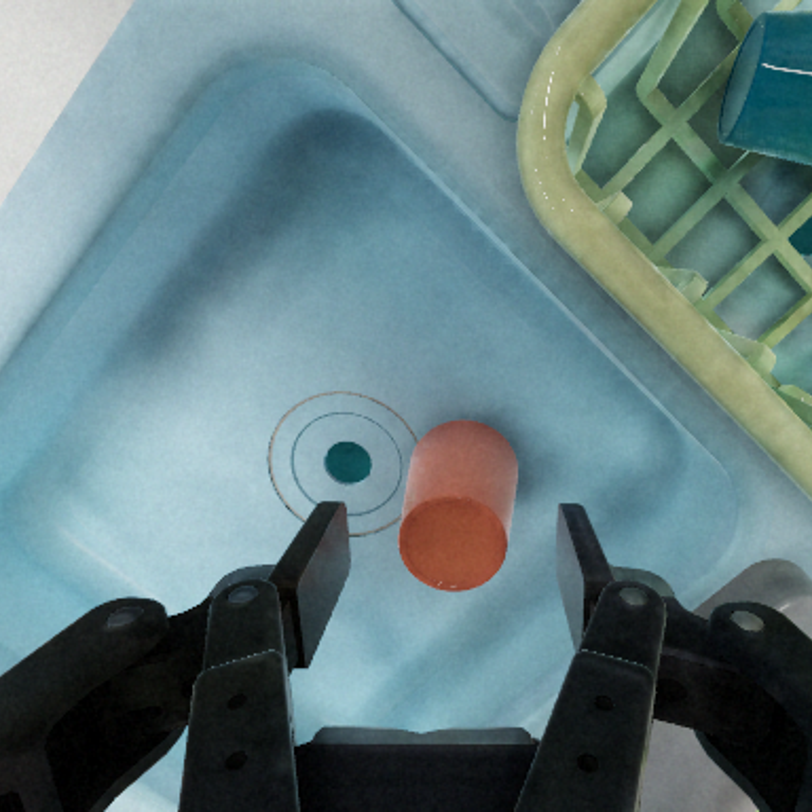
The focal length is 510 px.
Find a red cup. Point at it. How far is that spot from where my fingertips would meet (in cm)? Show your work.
Where the fingertips would meet: pixel (452, 524), depth ≈ 14.4 cm
Red cup: pixel (447, 493), depth ≈ 13.9 cm
Forward = object depth − fingertip depth = 13.9 − 14.4 = -0.5 cm
Right of the fingertips ≈ -0.1 cm
Down from the fingertips ≈ -0.9 cm
Total distance = √(forward² + right² + down²) = √((-0.5)² + (-0.1)² + (-0.9)²) = 1.0 cm
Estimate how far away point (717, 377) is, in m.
0.115
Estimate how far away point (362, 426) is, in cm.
19.2
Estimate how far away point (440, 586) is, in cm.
14.6
